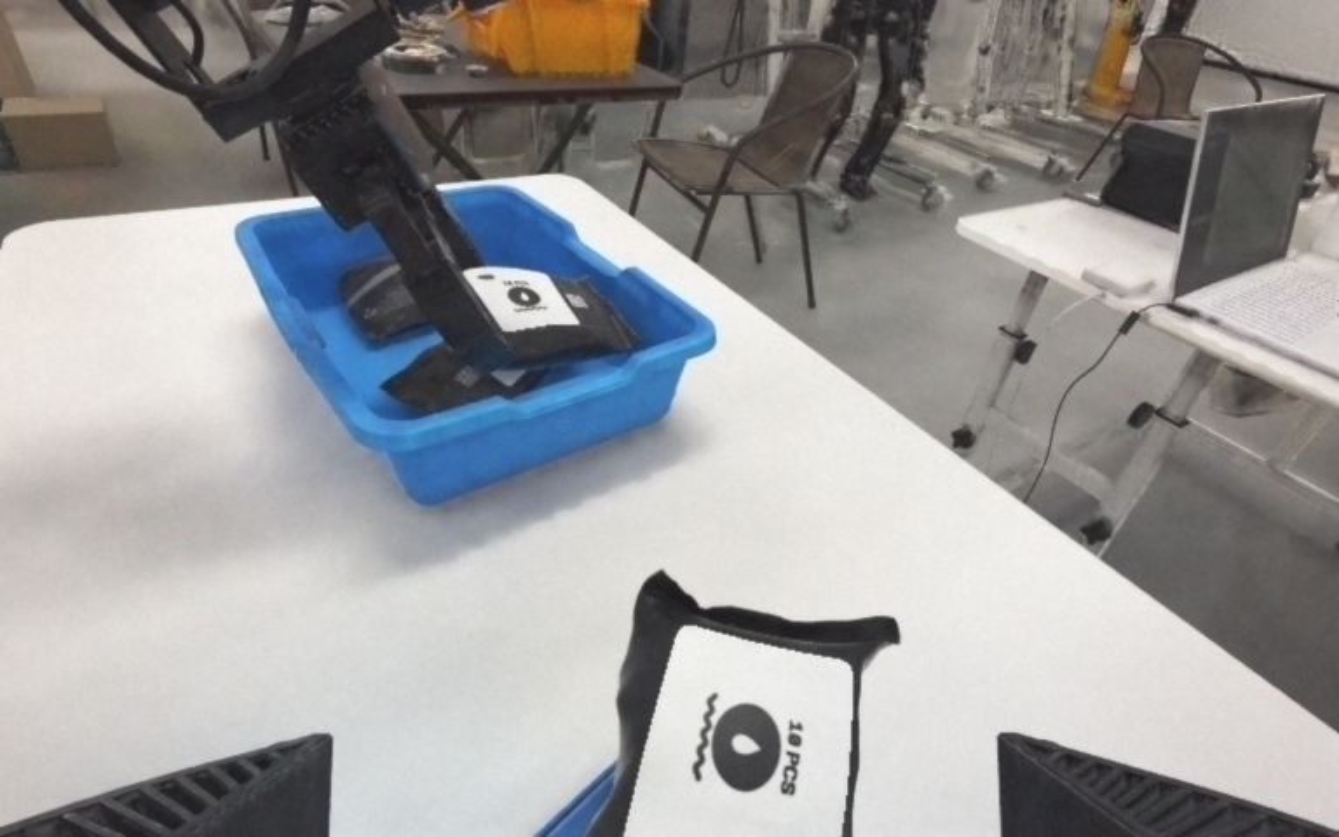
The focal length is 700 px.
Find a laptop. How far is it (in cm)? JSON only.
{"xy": [1245, 149], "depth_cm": 89.4}
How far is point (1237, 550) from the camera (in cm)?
160.3
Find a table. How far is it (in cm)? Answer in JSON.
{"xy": [1052, 253], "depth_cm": 102.0}
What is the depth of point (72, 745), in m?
0.29
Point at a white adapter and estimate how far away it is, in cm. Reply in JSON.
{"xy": [1128, 281], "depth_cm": 91.8}
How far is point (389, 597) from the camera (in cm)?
36.6
